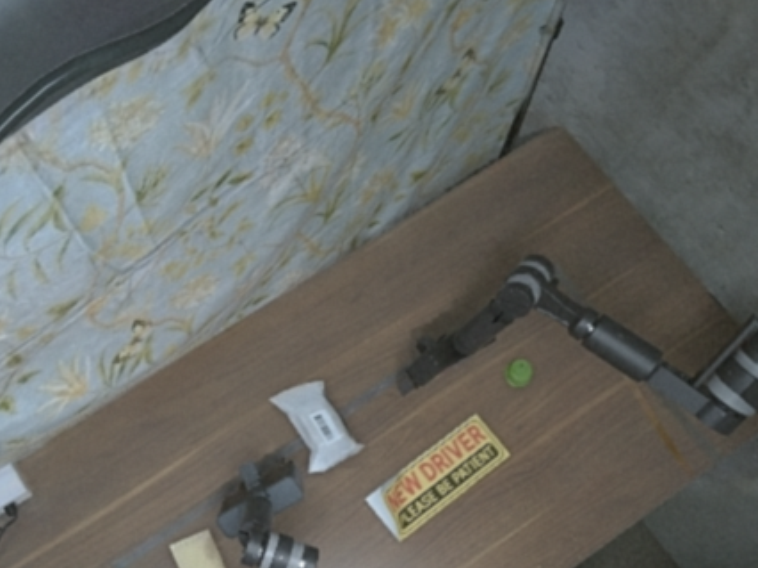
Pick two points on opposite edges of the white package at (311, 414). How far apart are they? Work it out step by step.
Actual span ≈ 16.6 cm
Opposite edges: (296, 386), (338, 462)
Span in pixels = √((338 − 296)² + (462 − 386)²) = 87 px
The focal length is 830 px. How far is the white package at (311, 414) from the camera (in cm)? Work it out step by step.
Depth = focal length × actual span / span in pixels = 830 × 16.6 / 87 = 158.4 cm
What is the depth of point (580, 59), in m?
1.602
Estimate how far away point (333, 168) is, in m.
1.275
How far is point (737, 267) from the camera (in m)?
1.548
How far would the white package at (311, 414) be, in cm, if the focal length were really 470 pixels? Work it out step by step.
Depth = focal length × actual span / span in pixels = 470 × 16.6 / 87 = 89.7 cm
